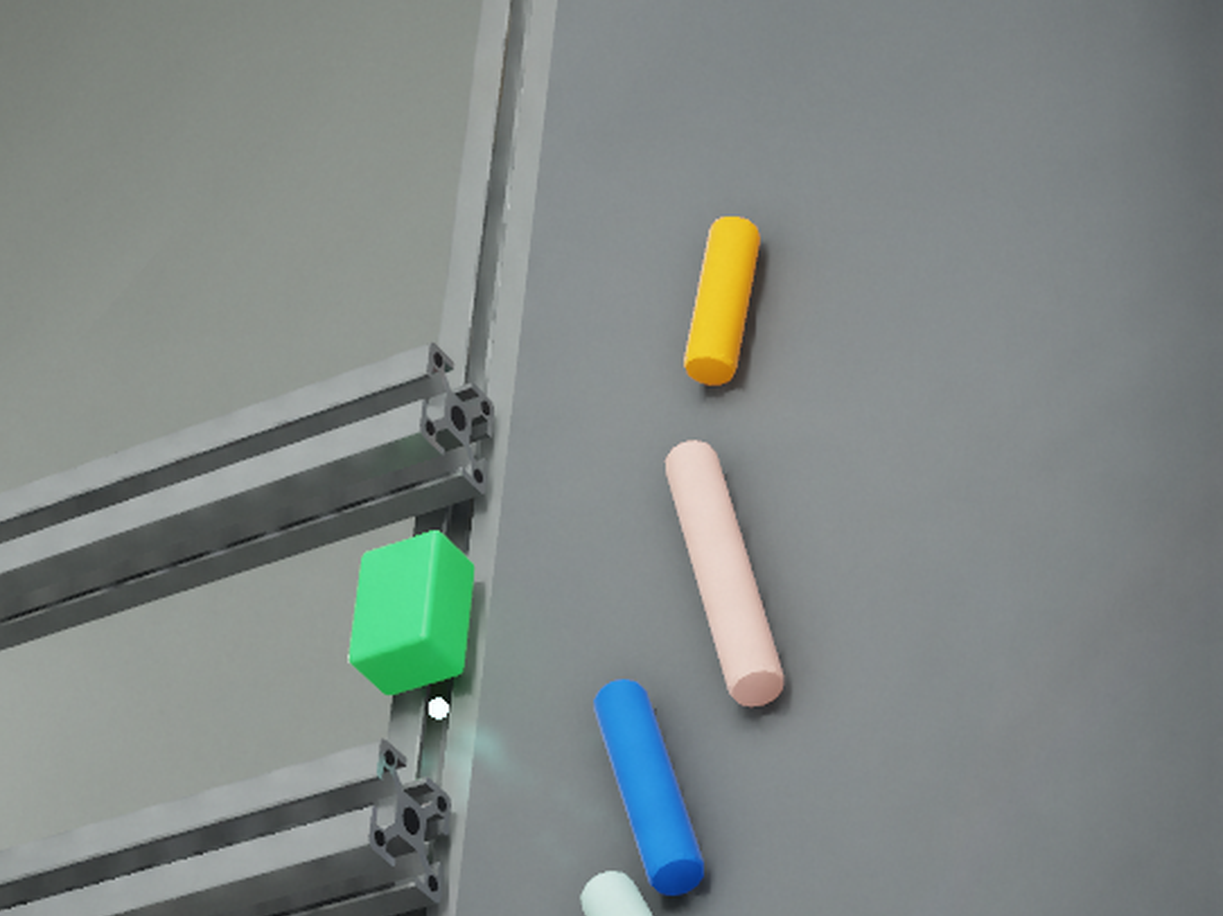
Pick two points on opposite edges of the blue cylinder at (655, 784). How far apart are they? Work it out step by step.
Physical size: about 1.3 cm
Edges: (621, 796), (675, 778)
Size in the image = sqrt((675 - 621)^2 + (796 - 778)^2) = 57 px
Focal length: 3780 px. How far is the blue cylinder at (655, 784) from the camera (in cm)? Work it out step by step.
Distance from the camera = focal length * physical size / size in the image = 3780 * 1.3 / 57 = 86.2 cm
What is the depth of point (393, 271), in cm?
231.0
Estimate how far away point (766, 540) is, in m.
0.89
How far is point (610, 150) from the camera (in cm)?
100.8
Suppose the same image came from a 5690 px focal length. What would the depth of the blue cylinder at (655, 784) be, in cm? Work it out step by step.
Distance from the camera = focal length * physical size / size in the image = 5690 * 1.3 / 57 = 129.8 cm
